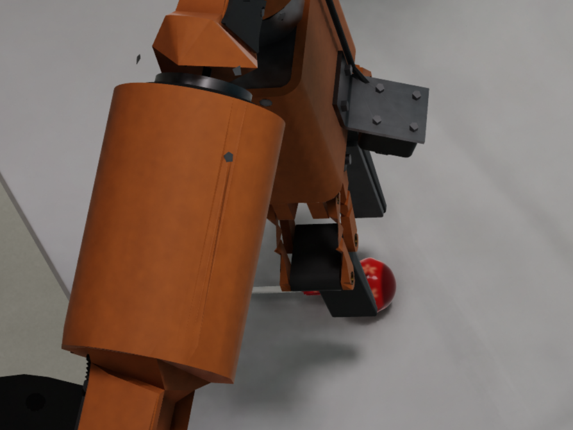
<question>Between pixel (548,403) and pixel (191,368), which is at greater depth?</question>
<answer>That would be pixel (548,403).</answer>
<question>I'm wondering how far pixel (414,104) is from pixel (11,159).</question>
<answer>The distance is about 27.6 centimetres.</answer>
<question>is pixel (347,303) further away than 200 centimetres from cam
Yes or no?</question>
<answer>No</answer>
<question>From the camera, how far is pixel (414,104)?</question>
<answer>The camera is 100.2 centimetres from pixel (414,104).</answer>
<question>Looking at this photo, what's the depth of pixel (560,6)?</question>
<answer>123.0 centimetres, roughly.</answer>
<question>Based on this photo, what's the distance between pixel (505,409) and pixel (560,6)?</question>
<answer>Best guess: 23.6 centimetres.</answer>
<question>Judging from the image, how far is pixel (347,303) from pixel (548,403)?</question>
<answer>approx 11.0 centimetres</answer>
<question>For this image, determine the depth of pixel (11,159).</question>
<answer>Depth: 119.8 centimetres.</answer>
